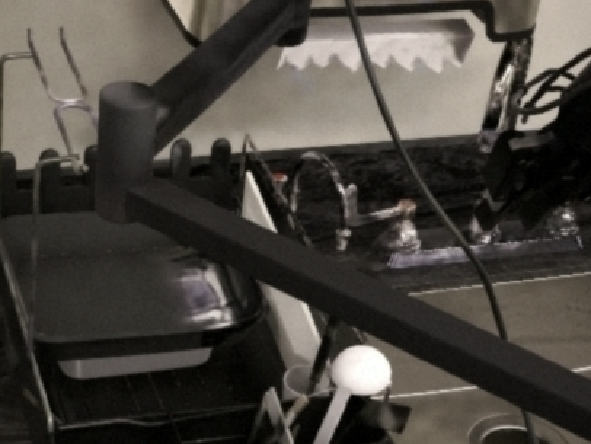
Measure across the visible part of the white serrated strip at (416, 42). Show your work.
Real span ≈ 4.2 cm
Edges: (416, 20), (418, 65)
Span in pixels = √((418 - 416)² + (65 - 20)²) = 45 px
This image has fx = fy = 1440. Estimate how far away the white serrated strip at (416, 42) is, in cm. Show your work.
Depth = focal length · real span / span in pixels = 1440 · 4.2 / 45 = 134.4 cm
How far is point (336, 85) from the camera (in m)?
1.544
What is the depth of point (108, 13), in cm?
141.1
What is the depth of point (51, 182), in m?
1.413
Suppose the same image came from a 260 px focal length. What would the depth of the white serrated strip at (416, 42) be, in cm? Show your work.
Depth = focal length · real span / span in pixels = 260 · 4.2 / 45 = 24.3 cm
